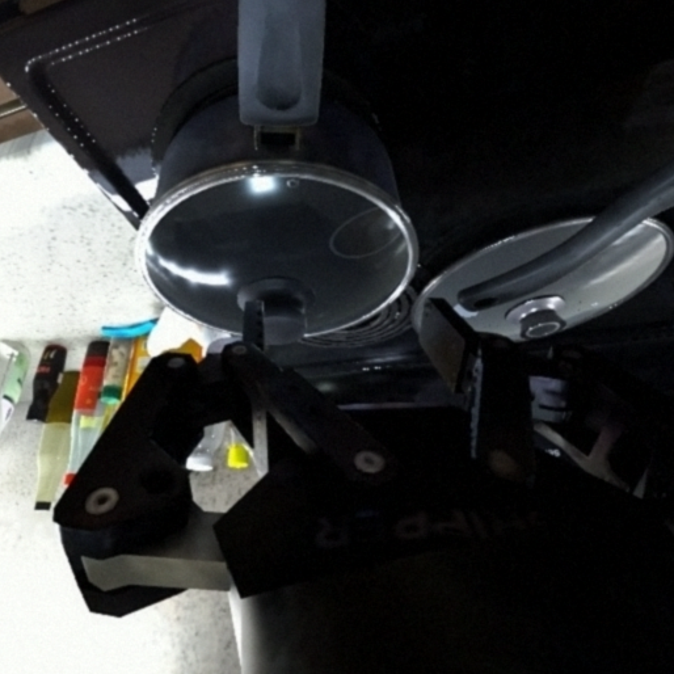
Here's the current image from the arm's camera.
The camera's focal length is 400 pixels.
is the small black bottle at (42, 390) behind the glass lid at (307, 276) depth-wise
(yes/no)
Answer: yes
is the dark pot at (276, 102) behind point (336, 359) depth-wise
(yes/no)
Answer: no
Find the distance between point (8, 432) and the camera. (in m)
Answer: The depth is 0.896 m.
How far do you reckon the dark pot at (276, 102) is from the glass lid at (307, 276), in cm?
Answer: Somewhere around 10.3 cm.
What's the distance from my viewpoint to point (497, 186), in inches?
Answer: Maybe 14.5 in.
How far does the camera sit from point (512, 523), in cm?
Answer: Around 7.8 cm.
